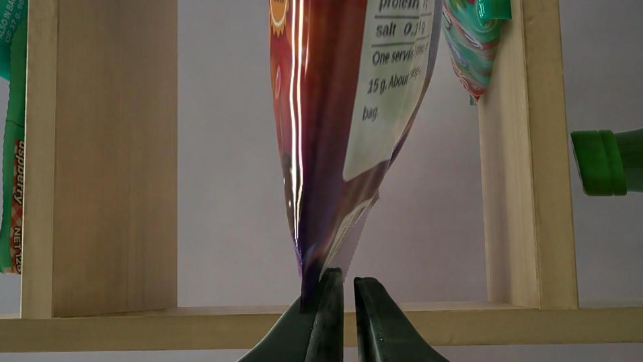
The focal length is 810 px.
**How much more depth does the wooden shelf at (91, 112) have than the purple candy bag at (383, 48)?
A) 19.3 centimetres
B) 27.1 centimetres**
B

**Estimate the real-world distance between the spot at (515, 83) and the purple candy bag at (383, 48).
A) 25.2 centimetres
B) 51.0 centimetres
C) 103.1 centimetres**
A

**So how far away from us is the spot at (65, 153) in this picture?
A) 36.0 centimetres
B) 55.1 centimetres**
A

